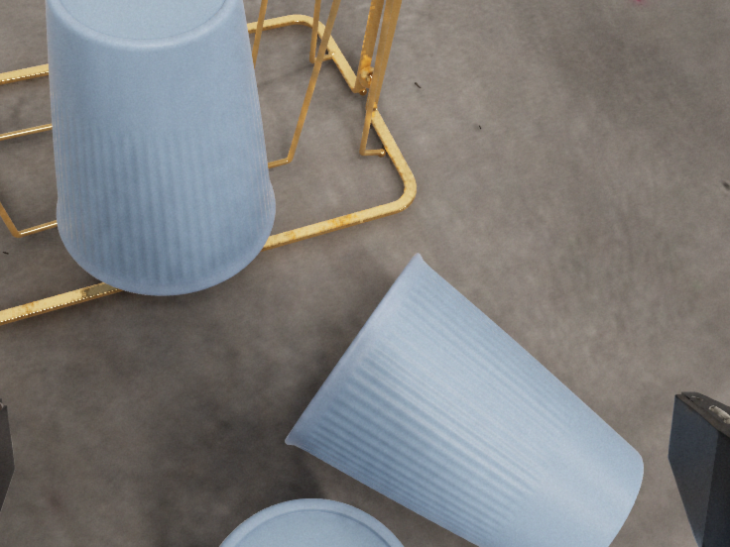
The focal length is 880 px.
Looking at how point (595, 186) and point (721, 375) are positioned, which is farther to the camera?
point (595, 186)

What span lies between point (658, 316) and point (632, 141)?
4.02 inches

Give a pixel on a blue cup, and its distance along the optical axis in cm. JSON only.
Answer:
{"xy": [516, 485], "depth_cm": 28.5}

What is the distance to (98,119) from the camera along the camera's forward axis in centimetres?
26.1

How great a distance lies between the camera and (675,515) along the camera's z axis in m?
0.35

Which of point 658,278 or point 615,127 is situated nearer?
point 658,278

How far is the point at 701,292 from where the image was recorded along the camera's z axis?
410mm

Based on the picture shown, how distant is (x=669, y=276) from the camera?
41.1cm

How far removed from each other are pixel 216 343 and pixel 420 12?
0.23 metres

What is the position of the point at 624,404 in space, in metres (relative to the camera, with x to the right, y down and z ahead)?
(0.110, 0.056, 0.374)

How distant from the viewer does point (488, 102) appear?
0.45 metres

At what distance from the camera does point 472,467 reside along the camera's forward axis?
0.935ft

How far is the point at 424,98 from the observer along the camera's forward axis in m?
0.45

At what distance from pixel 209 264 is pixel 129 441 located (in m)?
0.08

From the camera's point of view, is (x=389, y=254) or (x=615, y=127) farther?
(x=615, y=127)

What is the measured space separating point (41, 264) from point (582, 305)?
0.777 ft

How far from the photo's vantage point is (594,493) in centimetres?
28.9

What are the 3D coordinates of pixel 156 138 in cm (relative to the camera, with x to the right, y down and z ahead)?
(-6.3, -4.1, 26.4)
